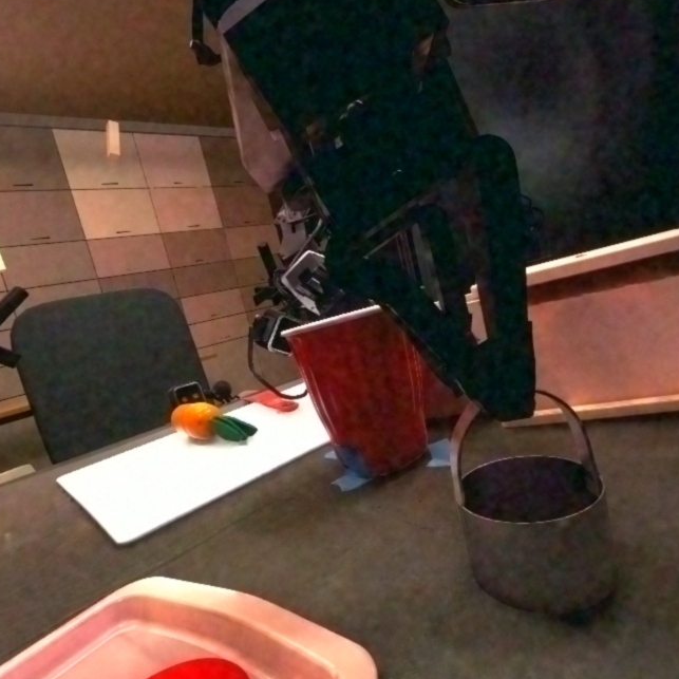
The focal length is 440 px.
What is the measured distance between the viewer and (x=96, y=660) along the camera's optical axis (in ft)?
0.584

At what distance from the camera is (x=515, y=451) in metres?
0.284

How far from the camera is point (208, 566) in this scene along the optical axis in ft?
0.769

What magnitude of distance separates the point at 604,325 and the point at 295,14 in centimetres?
28.3

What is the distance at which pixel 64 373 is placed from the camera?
112.7cm

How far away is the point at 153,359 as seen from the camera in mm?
1258

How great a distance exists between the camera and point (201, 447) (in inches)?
18.44

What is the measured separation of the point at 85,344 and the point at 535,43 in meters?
1.200

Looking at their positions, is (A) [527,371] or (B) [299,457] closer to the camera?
(A) [527,371]

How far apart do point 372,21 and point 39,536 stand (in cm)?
40.5

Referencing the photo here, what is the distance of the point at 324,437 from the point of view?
39.8 cm

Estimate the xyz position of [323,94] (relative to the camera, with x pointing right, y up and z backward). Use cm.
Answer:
(-0.3, 4.5, -8.4)

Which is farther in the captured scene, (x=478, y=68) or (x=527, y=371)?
(x=478, y=68)

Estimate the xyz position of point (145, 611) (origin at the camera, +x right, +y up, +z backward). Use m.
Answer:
(-0.088, -0.124, -0.197)

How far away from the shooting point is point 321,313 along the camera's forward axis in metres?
0.452

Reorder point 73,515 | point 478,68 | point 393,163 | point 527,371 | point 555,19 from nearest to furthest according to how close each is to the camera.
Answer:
point 393,163 < point 527,371 < point 73,515 < point 555,19 < point 478,68
